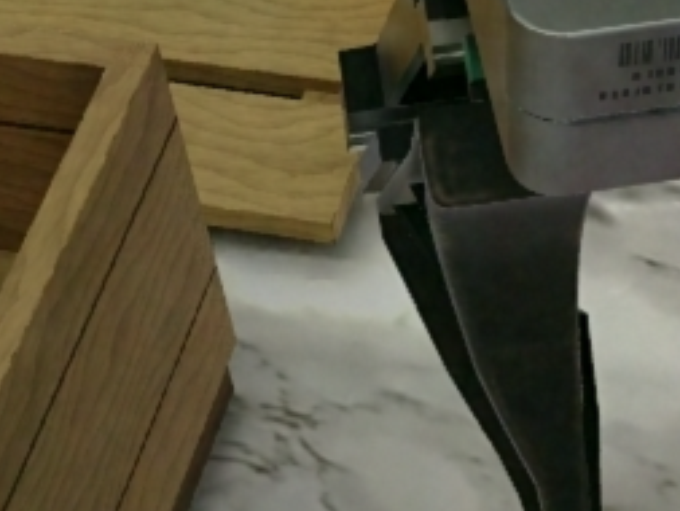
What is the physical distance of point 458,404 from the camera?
540 millimetres

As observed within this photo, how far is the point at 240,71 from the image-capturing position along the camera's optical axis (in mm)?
599

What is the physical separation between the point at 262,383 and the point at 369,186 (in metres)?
0.182

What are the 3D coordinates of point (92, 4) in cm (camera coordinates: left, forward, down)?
(6.5, 62.0, -6.6)

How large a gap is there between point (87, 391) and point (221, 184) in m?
0.132

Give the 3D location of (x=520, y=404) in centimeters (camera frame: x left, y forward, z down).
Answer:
(-2.6, 33.9, 2.2)

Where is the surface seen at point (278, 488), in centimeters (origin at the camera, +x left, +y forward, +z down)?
(1.4, 53.1, 5.3)

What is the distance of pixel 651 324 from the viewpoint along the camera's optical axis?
54.8 cm

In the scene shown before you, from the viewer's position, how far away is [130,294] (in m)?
0.465

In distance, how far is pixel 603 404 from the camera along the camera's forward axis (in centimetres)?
53.4

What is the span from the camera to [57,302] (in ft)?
1.413

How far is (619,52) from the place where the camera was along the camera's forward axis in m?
0.232

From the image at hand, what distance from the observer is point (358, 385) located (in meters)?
0.547

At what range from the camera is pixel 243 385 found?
1.810ft
